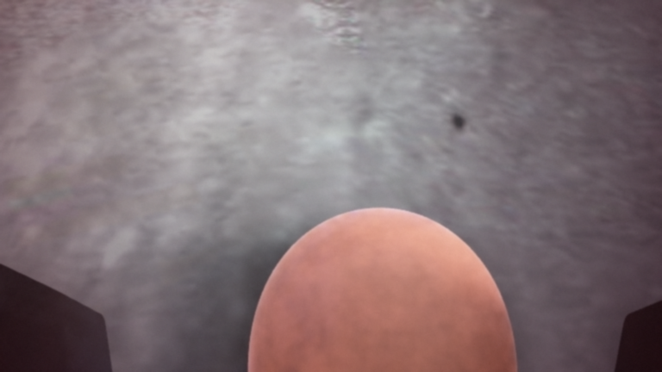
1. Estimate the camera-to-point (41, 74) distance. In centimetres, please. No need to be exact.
About 18 cm from the camera.
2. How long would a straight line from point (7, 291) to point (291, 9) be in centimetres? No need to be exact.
About 14 cm apart.
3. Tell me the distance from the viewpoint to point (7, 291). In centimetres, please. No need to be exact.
Its depth is about 7 cm.
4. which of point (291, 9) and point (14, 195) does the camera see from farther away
Point (291, 9) is further away.
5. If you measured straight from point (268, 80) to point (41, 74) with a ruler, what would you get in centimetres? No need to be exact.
I'd say 6 cm.
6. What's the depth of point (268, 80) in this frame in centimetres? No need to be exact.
18 cm, roughly.
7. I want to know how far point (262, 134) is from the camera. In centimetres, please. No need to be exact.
Looks like 17 cm.
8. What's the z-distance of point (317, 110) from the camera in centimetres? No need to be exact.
The depth is 17 cm.
